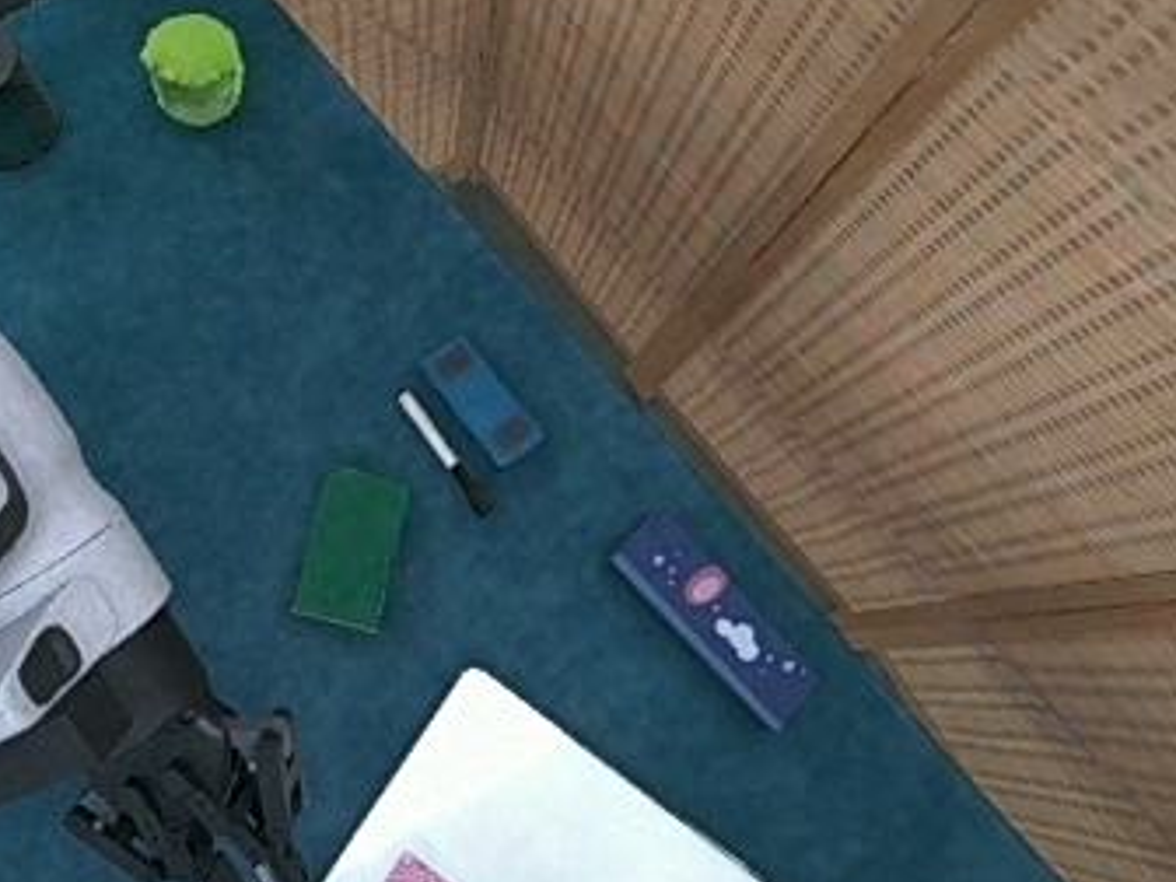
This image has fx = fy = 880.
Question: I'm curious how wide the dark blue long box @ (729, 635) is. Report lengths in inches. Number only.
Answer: 2.5

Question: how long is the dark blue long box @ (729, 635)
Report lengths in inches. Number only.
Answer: 6.4

